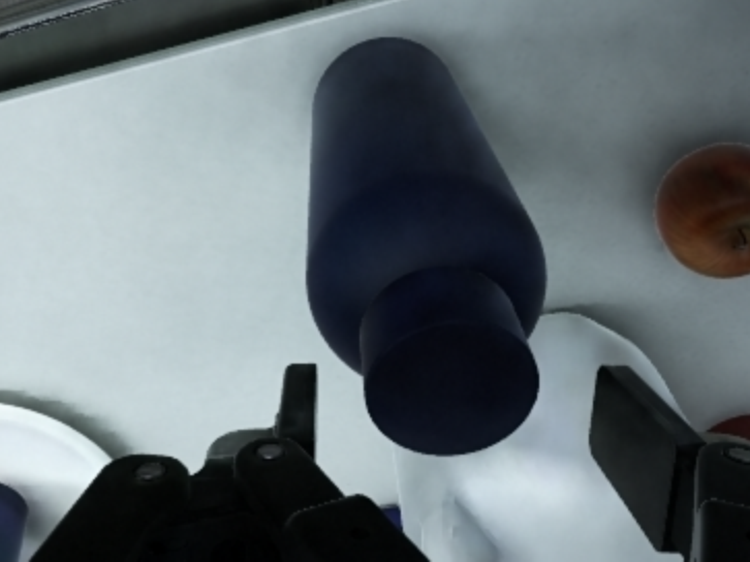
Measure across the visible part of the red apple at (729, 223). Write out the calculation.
Physical size ≈ 6.5 cm
Endpoints: (729, 143), (729, 278)
Size in pixels = 278 - 143 = 135 px
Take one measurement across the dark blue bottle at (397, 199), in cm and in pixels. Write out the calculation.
Physical size ≈ 6.4 cm
Endpoints: (307, 220), (507, 175)
Size in pixels = √((507 - 307)² + (220 - 175)²) = 205 px
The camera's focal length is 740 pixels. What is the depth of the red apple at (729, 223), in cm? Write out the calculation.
Distance from the camera = focal length × physical size / size in pixels = 740 × 6.5 / 135 = 35.6 cm
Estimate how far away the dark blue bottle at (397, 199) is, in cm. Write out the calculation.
Distance from the camera = focal length × physical size / size in pixels = 740 × 6.4 / 205 = 23.1 cm
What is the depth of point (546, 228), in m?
0.40
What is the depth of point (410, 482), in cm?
36.7
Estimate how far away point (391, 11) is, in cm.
34.7
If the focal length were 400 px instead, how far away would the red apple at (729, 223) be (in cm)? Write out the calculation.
Distance from the camera = focal length × physical size / size in pixels = 400 × 6.5 / 135 = 19.3 cm
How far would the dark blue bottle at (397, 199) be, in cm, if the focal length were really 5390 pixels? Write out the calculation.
Distance from the camera = focal length × physical size / size in pixels = 5390 × 6.4 / 205 = 168.3 cm
